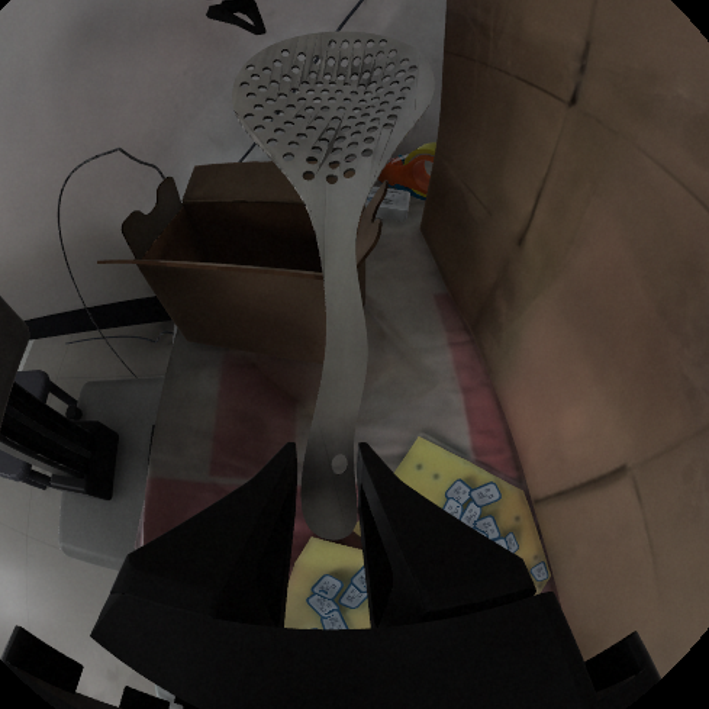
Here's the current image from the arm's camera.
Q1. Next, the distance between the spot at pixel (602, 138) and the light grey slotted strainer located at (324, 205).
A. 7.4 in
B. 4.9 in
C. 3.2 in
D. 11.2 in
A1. A. 7.4 in

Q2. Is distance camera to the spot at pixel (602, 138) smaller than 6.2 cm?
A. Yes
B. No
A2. B. No

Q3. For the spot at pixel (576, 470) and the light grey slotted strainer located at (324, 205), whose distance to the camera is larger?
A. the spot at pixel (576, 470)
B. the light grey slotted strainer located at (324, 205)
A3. A. the spot at pixel (576, 470)

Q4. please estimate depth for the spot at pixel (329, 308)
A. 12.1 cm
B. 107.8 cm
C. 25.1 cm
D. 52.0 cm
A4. A. 12.1 cm

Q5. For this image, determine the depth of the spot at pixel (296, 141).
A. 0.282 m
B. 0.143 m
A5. B. 0.143 m

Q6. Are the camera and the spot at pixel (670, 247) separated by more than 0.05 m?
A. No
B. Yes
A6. B. Yes

